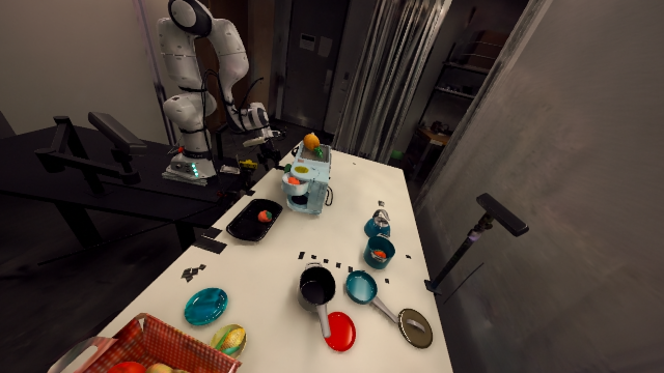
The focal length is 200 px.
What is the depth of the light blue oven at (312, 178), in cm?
91.9
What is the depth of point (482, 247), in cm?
96.0
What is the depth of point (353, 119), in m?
2.649
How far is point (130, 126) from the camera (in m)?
1.986
